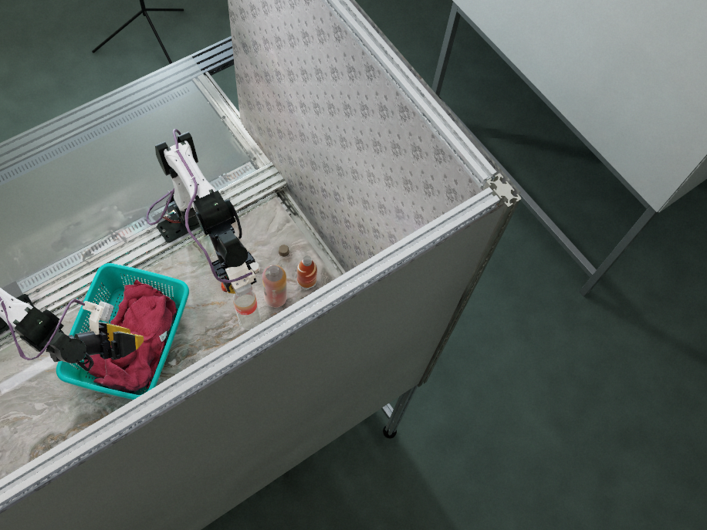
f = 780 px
Which is farther from the spot the photo was taken from, the spot at pixel (x=76, y=356) or the dark red garment seen at (x=163, y=314)?
(A) the dark red garment seen at (x=163, y=314)
(B) the spot at pixel (x=76, y=356)
(A)
Is it the spot at pixel (x=659, y=210) or the orange-brown bottle seen at (x=307, y=275) that's closer to the camera?
(A) the orange-brown bottle seen at (x=307, y=275)
(B) the spot at pixel (x=659, y=210)
(A)
Which object has the greater depth, the spot at pixel (x=238, y=462) or the drink bottle seen at (x=270, y=277)?
(A) the spot at pixel (x=238, y=462)
(B) the drink bottle seen at (x=270, y=277)
(B)
Depth estimate for the spot at pixel (x=104, y=400), please.
(A) 0.59 m
(B) 1.12 m
(C) 2.13 m
(D) 4.05 m
(C)
Estimate the camera's range to the spot at pixel (x=413, y=228).
(A) 1.79 m
(B) 3.17 m
(A)
The spot at pixel (x=506, y=37) closer than 6 m to the lens?
(A) No
(B) Yes
(B)
